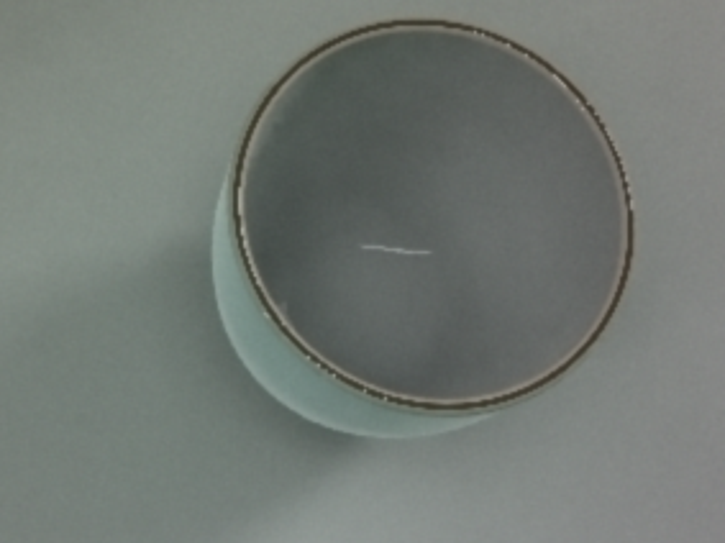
Not the pixel distance, the real one: how far is the spot at <541, 216> from the light blue cup near <490, 183>? (in millimeters) Digits only.
Answer: 16
Tell me the distance from the camera to the light blue cup near <490, 183>. (in millimeters) Digits only.
Answer: 271
Which is farther from the spot the photo was taken from, the spot at <464, 218> or the spot at <500, 62>?
Answer: spot at <464, 218>
What is the distance between the camera and the spot at <687, 480>? (in millimeters) Digits only.
Answer: 300
what depth is the spot at <55, 487> at
(in millimeters) Digits only.
Answer: 267
